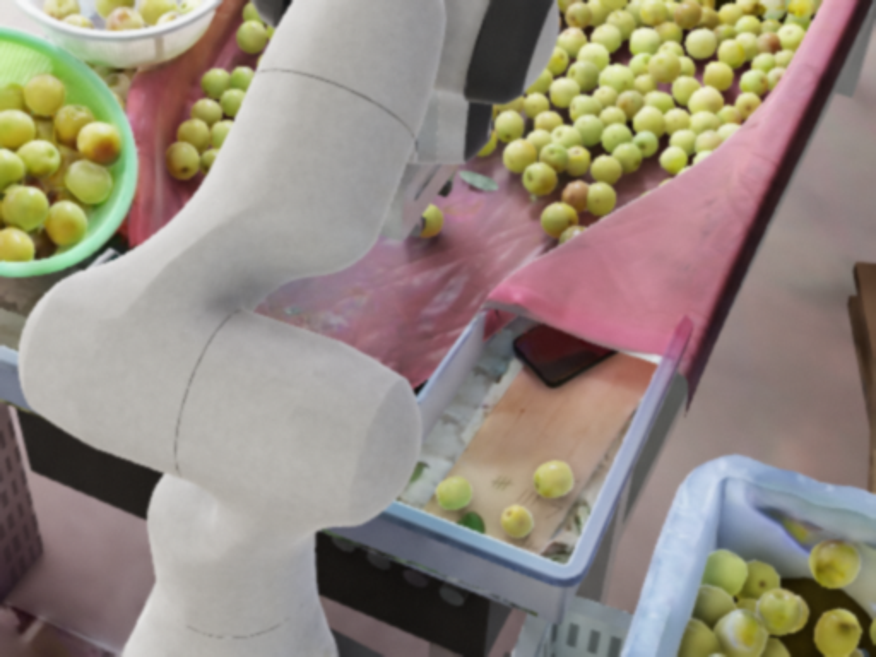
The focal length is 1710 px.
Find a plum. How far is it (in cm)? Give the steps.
Position in the image: (558, 223)
Opposite edges: (544, 229), (572, 207)
Size in the image = √((572 − 544)² + (229 − 207)²) = 36 px
Physical size ≈ 3.8 cm
Depth = focal length × physical size / size in the image = 1710 × 3.8 / 36 = 180.5 cm
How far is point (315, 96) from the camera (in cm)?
102.9
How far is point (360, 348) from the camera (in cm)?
173.3
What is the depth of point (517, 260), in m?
1.80
